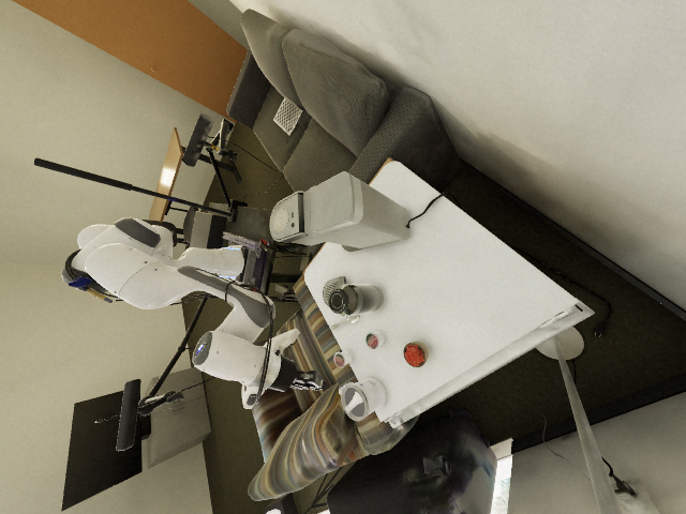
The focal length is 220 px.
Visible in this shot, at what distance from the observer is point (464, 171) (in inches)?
47.41

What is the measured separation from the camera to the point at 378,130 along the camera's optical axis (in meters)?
0.828

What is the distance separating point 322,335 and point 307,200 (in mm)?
615

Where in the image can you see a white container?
[375, 391]

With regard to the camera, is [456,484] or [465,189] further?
[465,189]

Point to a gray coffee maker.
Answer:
(319, 207)

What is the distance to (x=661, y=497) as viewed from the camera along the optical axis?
46.8 cm

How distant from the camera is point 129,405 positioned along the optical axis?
2.072 feet

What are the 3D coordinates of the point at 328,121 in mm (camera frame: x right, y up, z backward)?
(-72, 676, -1083)

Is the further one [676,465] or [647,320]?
[647,320]

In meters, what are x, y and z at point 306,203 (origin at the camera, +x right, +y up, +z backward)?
(-0.090, 0.129, -0.529)

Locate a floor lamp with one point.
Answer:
(608, 499)

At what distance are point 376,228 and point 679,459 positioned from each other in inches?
35.21

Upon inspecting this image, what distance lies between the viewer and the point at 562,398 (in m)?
0.889

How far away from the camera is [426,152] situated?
90.3 centimetres

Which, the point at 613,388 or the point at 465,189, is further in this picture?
the point at 465,189

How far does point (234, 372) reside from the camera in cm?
46.3

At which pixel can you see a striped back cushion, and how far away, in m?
(327, 426), 0.734 m

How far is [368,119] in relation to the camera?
793 millimetres

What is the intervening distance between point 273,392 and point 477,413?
106.8cm

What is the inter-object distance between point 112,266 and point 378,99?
0.891 m
